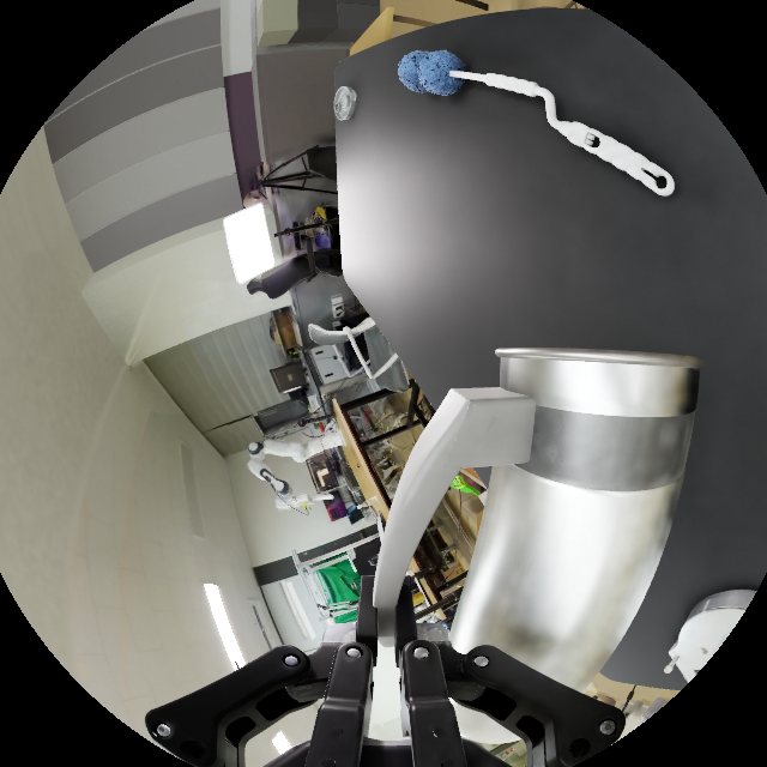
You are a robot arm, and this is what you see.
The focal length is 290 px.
Getting the TCP in line with the brush at pixel <423, 73> takes 4.3 centimeters to the right and 42.1 centimeters up.
Along the gripper's pointing direction, the brush at pixel <423, 73> lies ahead of the fingertips by 12.8 centimeters.
